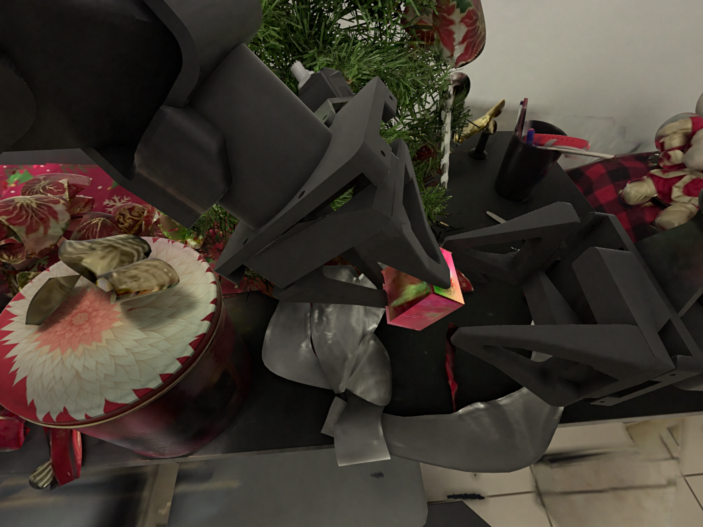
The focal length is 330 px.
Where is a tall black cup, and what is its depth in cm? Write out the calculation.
Location: (528, 148)
Opposite edges: (521, 201), (565, 133)
Apparent size = √((565 - 521)² + (201 - 133)²) = 81 px
True size ≈ 13.5 cm
Depth = focal length · true size / apparent size = 330 · 13.5 / 81 = 55.0 cm
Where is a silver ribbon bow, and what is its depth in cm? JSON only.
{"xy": [358, 376], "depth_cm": 37.3}
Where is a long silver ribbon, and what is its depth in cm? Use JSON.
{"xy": [496, 444], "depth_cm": 35.3}
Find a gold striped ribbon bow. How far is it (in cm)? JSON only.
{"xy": [123, 254], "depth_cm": 25.5}
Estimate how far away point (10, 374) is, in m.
0.226
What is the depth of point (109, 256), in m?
0.249
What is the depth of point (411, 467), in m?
0.606
